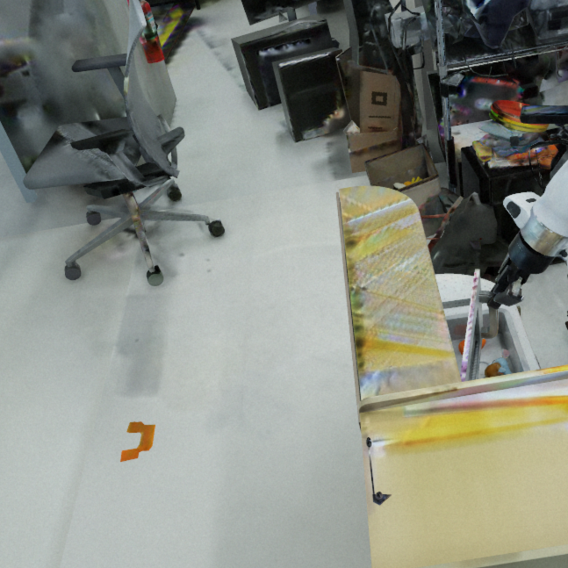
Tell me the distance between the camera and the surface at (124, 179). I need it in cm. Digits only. 293
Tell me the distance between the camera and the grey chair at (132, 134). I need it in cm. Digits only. 268
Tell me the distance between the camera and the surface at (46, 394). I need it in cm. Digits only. 276
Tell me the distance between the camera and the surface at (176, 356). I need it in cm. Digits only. 277
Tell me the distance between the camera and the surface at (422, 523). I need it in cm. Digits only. 95
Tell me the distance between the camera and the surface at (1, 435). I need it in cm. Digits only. 266
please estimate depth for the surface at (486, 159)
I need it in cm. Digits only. 248
